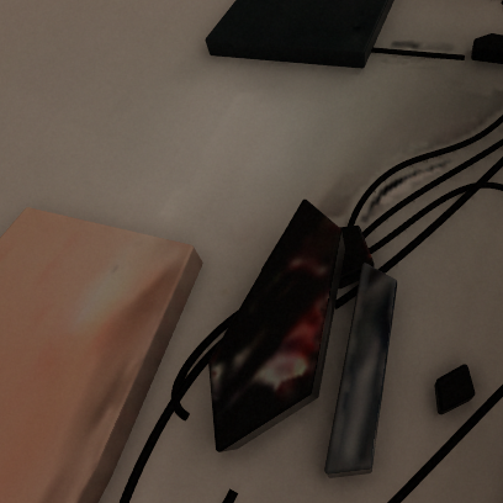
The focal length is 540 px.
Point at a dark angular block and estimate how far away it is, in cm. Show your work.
Position in the image: (258, 354)
Endpoints: (220, 452), (343, 241)
Apparent span = sqrt((343 - 220)^2 + (452 - 241)^2) = 244 px
Physical span ≈ 10.7 cm
Depth = focal length * physical span / apparent span = 540 * 10.7 / 244 = 23.7 cm
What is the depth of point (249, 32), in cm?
38.9
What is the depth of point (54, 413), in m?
0.253
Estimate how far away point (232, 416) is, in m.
0.229
